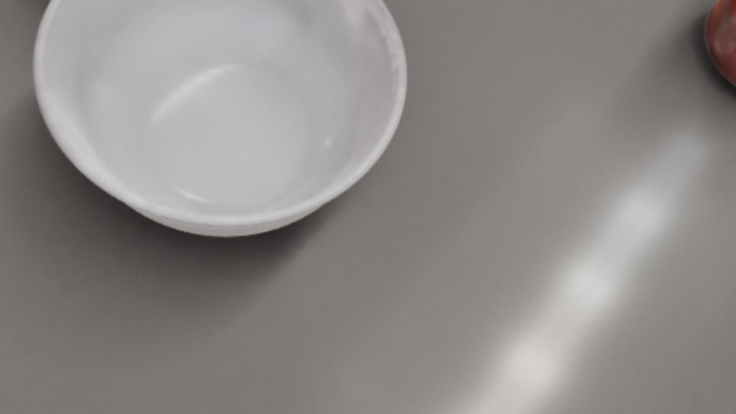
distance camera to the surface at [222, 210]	32.7 centimetres.
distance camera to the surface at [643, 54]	41.6 centimetres.
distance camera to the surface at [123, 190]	26.9 centimetres.
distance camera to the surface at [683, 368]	34.9 centimetres.
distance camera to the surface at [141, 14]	33.4 centimetres.
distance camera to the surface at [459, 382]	33.2 centimetres.
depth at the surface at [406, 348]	33.4 centimetres.
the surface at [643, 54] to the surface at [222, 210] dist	22.7 centimetres.
